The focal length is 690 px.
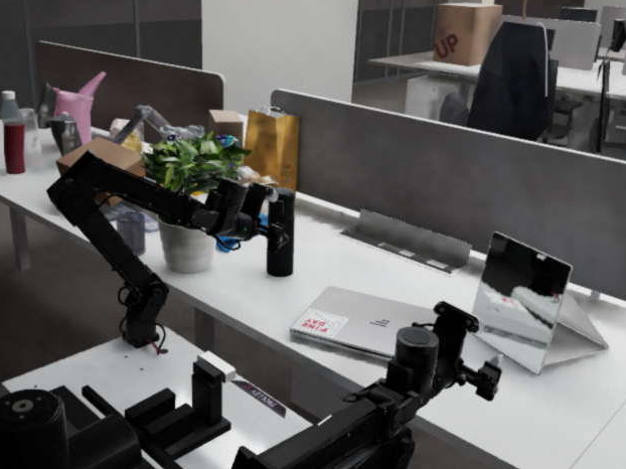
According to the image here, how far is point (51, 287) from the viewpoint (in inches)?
125.76

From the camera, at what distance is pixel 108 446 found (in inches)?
23.92

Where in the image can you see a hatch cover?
(400, 238)

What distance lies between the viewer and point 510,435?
47.01 inches

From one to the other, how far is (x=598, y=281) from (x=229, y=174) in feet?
3.010

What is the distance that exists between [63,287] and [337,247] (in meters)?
1.801

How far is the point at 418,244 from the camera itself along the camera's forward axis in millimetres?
1935

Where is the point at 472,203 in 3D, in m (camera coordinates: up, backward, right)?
(0.081, -1.837, 0.420)

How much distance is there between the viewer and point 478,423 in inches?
48.01

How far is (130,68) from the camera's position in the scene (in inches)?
105.30

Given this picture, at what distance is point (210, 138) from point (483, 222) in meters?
0.742

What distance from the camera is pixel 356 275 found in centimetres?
174.9

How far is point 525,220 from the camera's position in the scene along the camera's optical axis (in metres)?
1.750

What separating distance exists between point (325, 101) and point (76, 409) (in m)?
1.227

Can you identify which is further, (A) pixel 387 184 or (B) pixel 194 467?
(A) pixel 387 184

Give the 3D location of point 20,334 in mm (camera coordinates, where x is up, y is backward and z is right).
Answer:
(-411, -2797, -1201)

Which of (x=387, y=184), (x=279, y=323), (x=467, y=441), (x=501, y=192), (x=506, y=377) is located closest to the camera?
(x=467, y=441)

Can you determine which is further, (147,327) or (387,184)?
(387,184)
